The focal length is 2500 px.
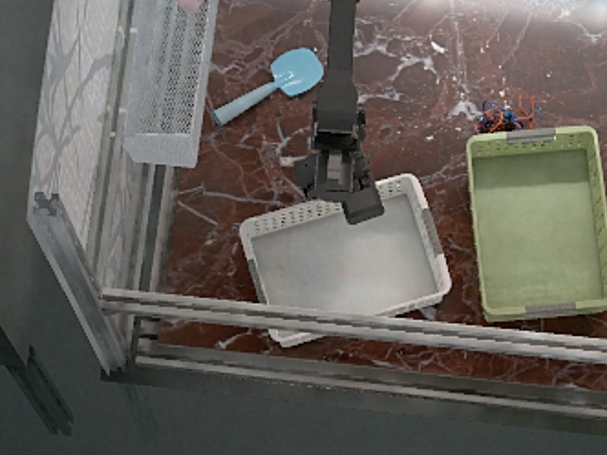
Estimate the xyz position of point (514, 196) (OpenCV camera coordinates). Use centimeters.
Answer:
(34.0, -5.0, 401.7)

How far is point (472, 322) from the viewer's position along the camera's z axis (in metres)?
3.999

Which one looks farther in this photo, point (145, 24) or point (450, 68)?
point (450, 68)

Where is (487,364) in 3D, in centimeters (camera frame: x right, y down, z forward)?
(29.3, 21.9, 398.0)

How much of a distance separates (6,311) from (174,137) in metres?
0.378

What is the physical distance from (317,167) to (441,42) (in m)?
0.443

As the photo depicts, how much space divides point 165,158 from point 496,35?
0.641 m

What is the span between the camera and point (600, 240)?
13.009 ft

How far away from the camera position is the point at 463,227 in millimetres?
4040

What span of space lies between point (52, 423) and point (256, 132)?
869 mm

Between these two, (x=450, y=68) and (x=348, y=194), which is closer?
(x=348, y=194)

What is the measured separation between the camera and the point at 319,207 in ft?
13.300

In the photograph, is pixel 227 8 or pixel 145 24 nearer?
pixel 145 24

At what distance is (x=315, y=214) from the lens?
4020 mm

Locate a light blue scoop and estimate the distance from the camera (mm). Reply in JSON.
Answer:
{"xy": [293, 70], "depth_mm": 4113}

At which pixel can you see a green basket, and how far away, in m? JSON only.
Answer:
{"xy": [558, 222], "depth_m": 4.005}

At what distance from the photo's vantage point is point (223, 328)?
157.69 inches

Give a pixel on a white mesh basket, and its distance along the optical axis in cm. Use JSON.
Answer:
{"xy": [145, 143], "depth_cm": 375.9}

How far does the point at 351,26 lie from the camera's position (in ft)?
12.309

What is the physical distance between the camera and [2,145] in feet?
11.878
